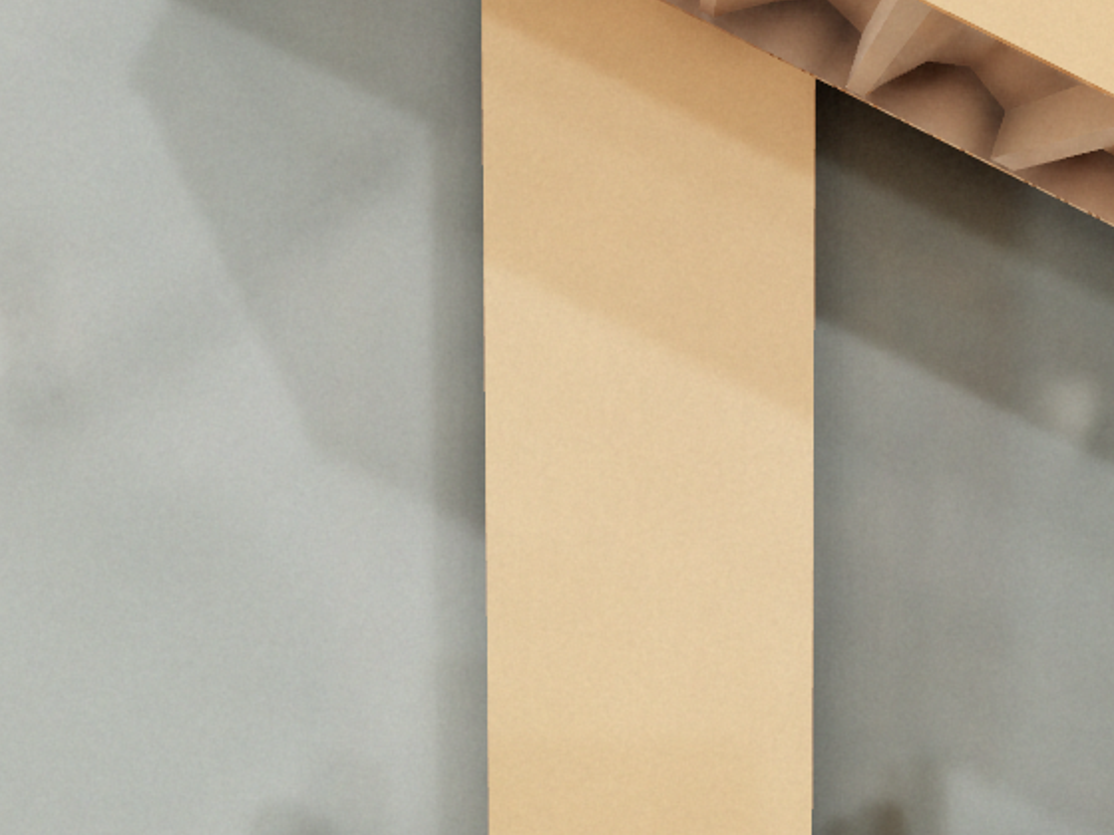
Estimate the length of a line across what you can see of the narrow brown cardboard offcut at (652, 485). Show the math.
Physical span ≈ 2.6 cm
Opposite edges: (485, 485), (813, 485)
Apparent span = 813 − 485 = 328 px
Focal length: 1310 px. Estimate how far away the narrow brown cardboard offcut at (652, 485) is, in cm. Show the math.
Depth = focal length × physical span / apparent span = 1310 × 2.6 / 328 = 10.4 cm
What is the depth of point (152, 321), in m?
0.129
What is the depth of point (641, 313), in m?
0.103
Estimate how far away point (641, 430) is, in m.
0.103
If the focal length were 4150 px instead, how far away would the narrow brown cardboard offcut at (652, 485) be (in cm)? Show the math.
Depth = focal length × physical span / apparent span = 4150 × 2.6 / 328 = 32.9 cm
